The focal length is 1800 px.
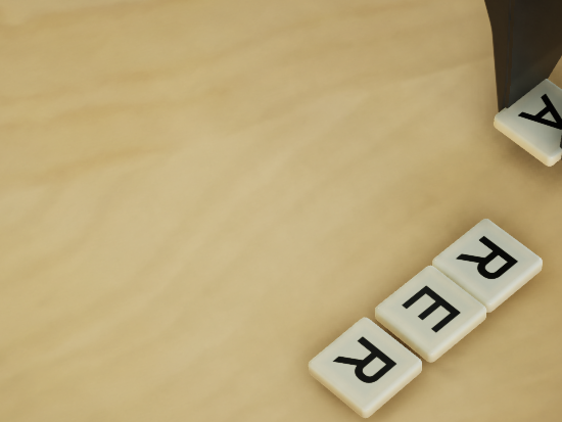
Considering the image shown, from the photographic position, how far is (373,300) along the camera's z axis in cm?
41.8

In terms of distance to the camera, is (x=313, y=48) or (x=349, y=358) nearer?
(x=349, y=358)

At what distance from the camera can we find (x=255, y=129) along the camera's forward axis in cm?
45.4

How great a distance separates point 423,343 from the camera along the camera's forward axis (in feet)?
1.326

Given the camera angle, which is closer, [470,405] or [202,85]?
[470,405]

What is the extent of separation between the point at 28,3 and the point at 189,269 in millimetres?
105

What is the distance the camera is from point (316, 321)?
0.415 meters

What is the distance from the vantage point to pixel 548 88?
44.0 centimetres

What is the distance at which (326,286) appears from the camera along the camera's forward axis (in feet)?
1.382

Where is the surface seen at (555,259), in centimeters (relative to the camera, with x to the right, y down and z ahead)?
(6.4, 1.1, 42.2)

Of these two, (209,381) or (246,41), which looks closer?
(209,381)

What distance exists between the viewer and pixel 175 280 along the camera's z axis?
1.396 ft

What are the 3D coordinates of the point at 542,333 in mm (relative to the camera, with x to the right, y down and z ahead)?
(59, 28, 409)

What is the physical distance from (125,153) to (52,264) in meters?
0.038

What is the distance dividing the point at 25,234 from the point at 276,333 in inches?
2.73

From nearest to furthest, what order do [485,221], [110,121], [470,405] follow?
[470,405] < [485,221] < [110,121]

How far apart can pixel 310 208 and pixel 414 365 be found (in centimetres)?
5.5

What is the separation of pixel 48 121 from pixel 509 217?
0.121 m

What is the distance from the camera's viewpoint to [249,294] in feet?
1.382

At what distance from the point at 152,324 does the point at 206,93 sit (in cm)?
7.4

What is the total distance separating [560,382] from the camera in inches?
15.75

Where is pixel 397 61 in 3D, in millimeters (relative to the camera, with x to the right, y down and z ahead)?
(30, -39, 466)

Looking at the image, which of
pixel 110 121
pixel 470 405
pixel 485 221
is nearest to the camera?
pixel 470 405
